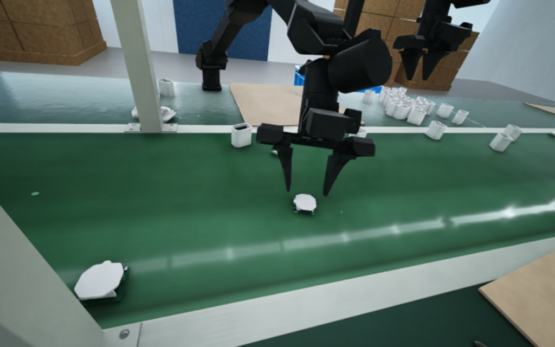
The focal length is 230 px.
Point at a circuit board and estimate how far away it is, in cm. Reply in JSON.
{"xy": [302, 201], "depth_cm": 37.5}
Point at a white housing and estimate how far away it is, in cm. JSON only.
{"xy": [238, 130], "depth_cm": 48.3}
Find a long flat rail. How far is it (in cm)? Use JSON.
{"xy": [18, 129], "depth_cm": 45.0}
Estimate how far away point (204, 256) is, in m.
0.29
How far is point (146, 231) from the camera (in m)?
0.31
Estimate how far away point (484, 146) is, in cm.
70.6
